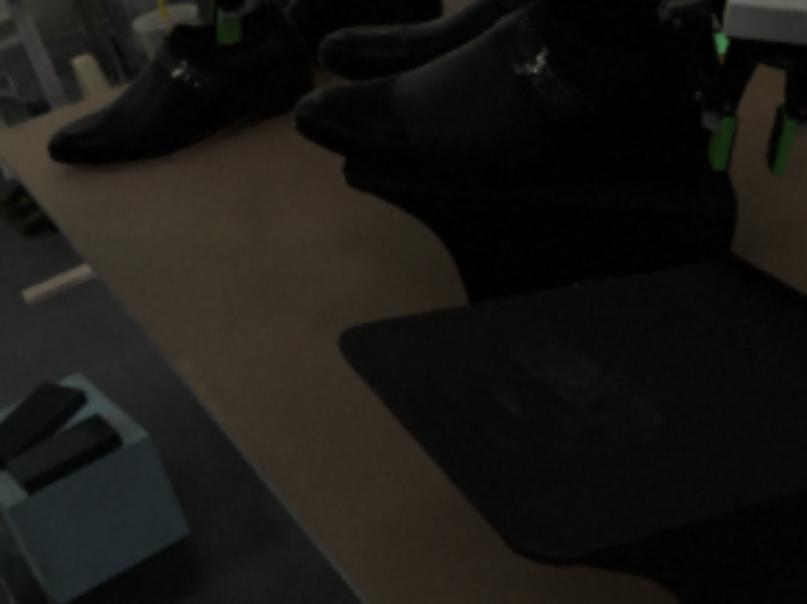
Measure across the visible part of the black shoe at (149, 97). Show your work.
Actual size ≈ 26.1 cm
Edge pixels: (58, 129), (305, 43)
Size in pixels = √((305 − 58)² + (129 − 43)²) = 262 px
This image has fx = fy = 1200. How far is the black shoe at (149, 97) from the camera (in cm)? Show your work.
Depth = focal length × actual size ÷ size in pixels = 1200 × 26.1 ÷ 262 = 119.5 cm
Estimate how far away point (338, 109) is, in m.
0.76
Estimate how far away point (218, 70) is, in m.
1.17
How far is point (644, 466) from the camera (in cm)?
50.0
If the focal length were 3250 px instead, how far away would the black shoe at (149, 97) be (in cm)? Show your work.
Depth = focal length × actual size ÷ size in pixels = 3250 × 26.1 ÷ 262 = 323.8 cm
